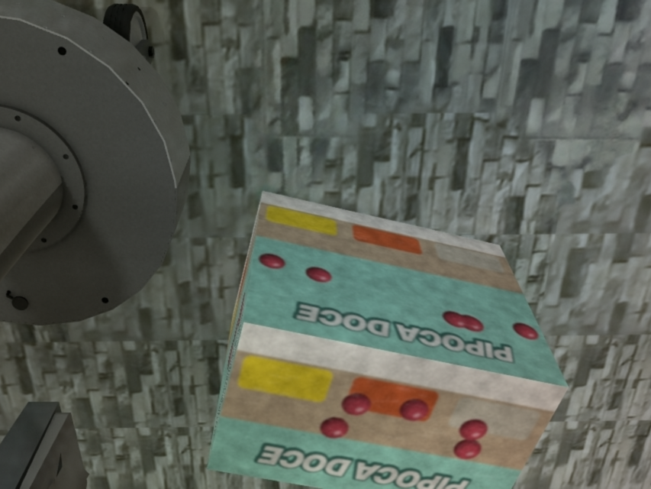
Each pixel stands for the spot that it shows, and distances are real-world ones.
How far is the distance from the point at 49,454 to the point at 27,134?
106.3cm

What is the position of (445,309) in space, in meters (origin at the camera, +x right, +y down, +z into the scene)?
(0.219, 0.119, 1.256)

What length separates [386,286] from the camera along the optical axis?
1275mm

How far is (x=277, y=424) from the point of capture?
1174 mm

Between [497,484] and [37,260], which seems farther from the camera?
[497,484]

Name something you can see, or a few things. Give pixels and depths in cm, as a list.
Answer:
- colourful printed box [390, 358]: 110.8 cm

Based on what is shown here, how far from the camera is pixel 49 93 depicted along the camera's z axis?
1029mm

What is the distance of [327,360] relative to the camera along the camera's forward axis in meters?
1.107

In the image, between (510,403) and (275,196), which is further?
(275,196)

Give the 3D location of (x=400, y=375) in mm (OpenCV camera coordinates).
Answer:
(123, 214, 1126)

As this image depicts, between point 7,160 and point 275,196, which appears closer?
point 7,160

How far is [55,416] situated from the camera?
0.097 m

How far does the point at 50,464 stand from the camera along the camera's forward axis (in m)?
0.090

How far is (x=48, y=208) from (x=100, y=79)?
8.32 inches

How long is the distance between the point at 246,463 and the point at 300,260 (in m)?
0.374

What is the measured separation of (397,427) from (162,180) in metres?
0.572

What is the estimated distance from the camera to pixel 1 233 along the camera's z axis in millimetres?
898

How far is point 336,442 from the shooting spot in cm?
119.6
